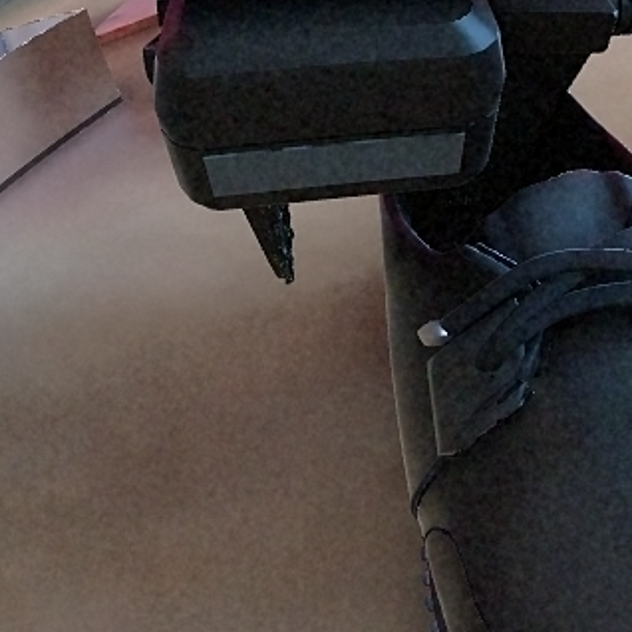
[INFO] viewer distance to the spot at <507, 150>: 14.3 centimeters
[INFO] the spot at <299, 495> z distance from camera: 20.6 centimeters
[INFO] sensor-to-spot at <114, 104> distance: 58.2 centimeters
[INFO] front-most of the spot at <545, 384>, the spot at <104, 207>: the spot at <545, 384>
[INFO] range the spot at <545, 384> to the spot at <36, 128>: 53.8 centimeters
